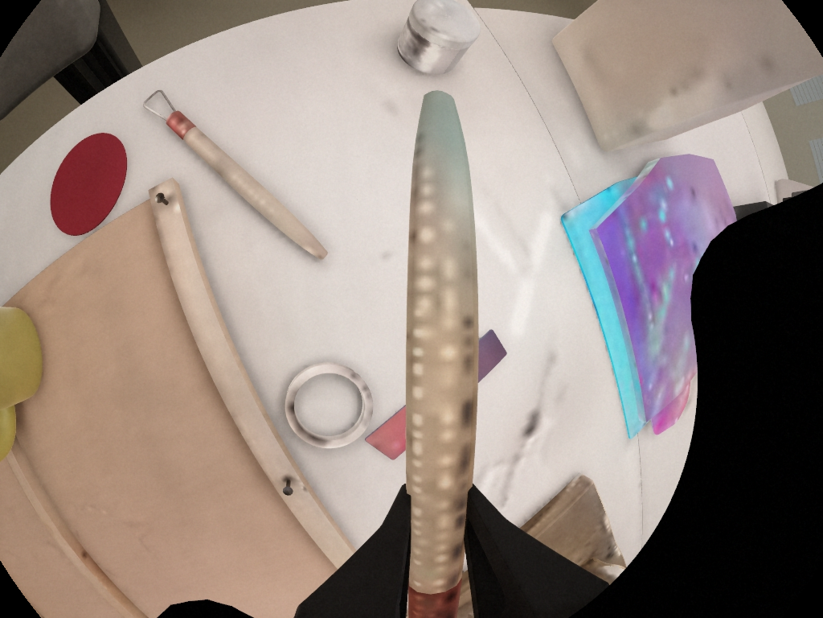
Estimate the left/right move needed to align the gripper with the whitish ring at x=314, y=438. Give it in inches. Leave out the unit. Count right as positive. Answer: -3.1
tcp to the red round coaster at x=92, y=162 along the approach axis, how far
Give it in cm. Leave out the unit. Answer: 9.2
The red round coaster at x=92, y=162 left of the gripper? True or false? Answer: True.
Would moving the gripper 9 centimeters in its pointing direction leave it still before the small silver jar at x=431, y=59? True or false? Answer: True.
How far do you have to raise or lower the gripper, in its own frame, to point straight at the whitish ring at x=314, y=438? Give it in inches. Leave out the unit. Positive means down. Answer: 1.7
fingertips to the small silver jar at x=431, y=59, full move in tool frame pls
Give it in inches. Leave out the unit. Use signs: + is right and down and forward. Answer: [0.3, -9.7, 7.0]
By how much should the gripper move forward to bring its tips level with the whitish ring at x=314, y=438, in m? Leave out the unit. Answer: 0.093
